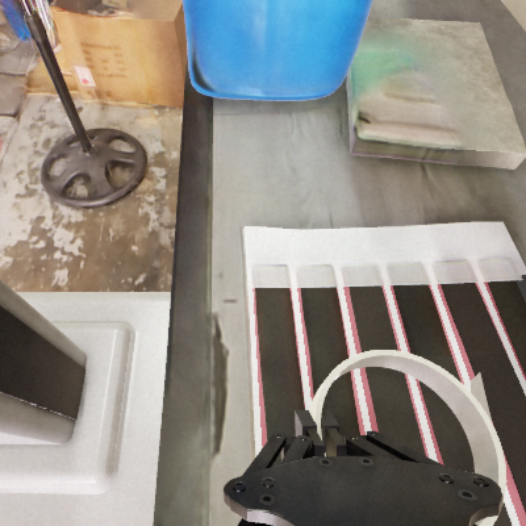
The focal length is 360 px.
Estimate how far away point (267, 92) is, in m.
0.38
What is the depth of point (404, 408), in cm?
23.0
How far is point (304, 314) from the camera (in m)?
0.26
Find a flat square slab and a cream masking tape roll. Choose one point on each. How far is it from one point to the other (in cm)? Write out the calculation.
Flat square slab: pixel (409, 62), depth ≈ 39.2 cm
Cream masking tape roll: pixel (476, 429), depth ≈ 17.7 cm
Offset in the image plane ≈ 30.8 cm
Depth offset = 39.2 - 17.7 = 21.5 cm
Distance = √(offset in the image plane² + depth offset²) = √(30.8² + 21.5²) = 37.6 cm
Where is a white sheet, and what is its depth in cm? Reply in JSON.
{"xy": [283, 257], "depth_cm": 29.1}
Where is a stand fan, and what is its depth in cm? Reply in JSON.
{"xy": [86, 159], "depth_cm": 140.3}
